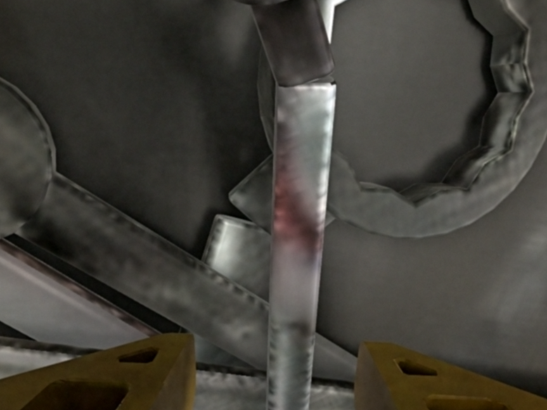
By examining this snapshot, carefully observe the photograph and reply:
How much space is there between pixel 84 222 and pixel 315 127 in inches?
1.97

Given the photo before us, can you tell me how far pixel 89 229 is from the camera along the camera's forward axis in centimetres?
10.6

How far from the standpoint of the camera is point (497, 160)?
0.390 ft

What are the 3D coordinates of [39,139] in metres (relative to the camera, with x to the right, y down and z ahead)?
(-0.042, -0.012, 0.100)

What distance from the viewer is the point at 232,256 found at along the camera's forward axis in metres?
0.121

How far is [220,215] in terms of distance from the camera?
0.395ft

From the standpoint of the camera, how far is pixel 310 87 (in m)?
0.080

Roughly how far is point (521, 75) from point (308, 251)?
0.064m

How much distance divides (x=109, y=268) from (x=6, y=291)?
0.080 feet

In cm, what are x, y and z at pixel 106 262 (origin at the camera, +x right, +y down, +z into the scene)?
(-3.3, 1.1, 10.8)

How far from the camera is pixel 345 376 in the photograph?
0.130m

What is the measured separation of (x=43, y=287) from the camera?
11.5 cm

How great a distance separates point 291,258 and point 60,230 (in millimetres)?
45

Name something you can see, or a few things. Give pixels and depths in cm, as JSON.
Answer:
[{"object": "loose steel spanner", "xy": [390, 217], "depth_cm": 11.3}]

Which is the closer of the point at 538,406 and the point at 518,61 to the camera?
the point at 538,406

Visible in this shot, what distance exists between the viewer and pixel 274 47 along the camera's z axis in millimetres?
76

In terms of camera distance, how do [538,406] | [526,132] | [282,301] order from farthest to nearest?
[526,132]
[282,301]
[538,406]

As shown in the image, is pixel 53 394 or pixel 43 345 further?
pixel 43 345
